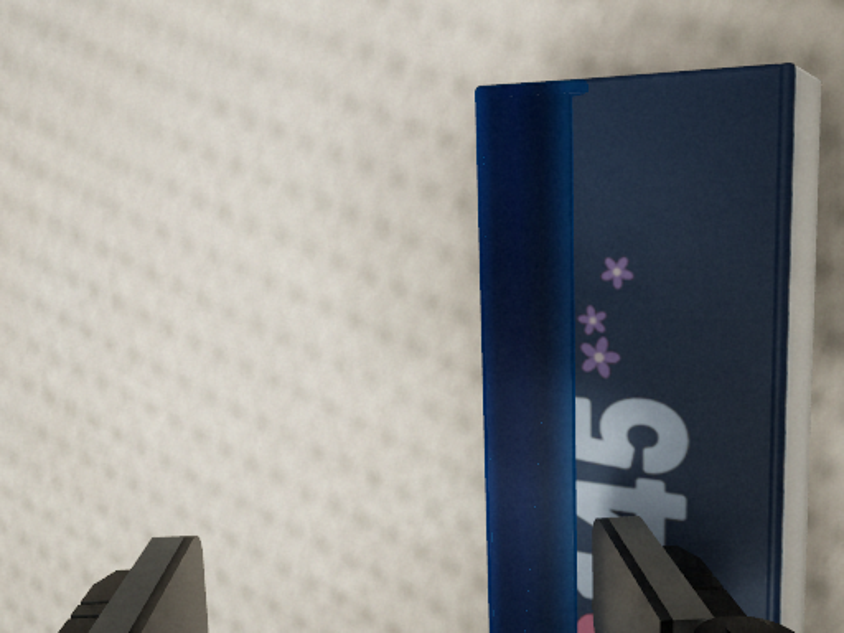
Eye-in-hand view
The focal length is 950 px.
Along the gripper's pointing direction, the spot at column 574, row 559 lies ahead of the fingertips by 11 mm.
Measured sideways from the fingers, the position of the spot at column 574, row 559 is 30 mm to the right.
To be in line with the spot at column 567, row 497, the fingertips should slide 28 mm to the right.
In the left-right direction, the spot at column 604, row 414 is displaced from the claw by 33 mm to the right.
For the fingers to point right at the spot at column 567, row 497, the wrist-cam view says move up.
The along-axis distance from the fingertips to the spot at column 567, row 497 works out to 11 mm.
